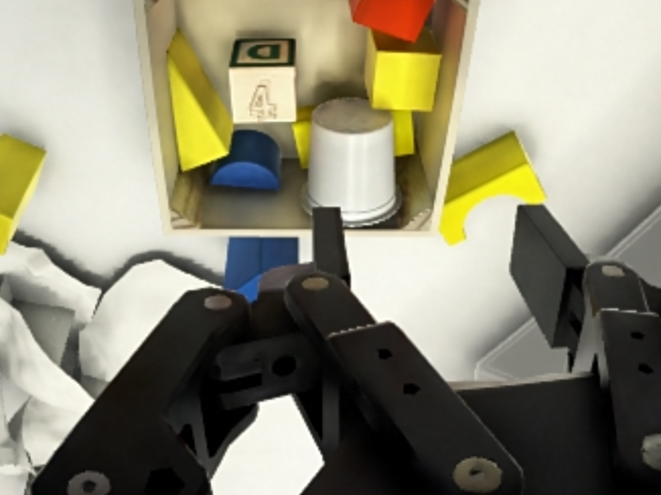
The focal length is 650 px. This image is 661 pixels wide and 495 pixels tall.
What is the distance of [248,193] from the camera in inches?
12.67

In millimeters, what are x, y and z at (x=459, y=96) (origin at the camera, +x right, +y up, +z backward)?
(53, 61, -256)

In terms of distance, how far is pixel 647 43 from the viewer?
0.30 m

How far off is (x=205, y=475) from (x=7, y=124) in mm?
312

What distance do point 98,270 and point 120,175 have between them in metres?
0.08

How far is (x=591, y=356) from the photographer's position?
0.11 meters

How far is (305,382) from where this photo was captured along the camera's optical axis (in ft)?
0.41

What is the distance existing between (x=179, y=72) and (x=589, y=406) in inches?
9.30

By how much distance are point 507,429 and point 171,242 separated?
325 millimetres

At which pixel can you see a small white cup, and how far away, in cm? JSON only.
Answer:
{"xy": [341, 179], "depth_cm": 28.9}

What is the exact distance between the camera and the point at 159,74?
25.8 centimetres

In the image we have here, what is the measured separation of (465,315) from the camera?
0.45 metres

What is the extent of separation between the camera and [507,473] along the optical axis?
7.3cm

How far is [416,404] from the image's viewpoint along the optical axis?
8.5 centimetres

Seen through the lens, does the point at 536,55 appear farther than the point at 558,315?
Yes

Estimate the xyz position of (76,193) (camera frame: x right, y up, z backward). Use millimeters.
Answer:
(-150, 30, -361)
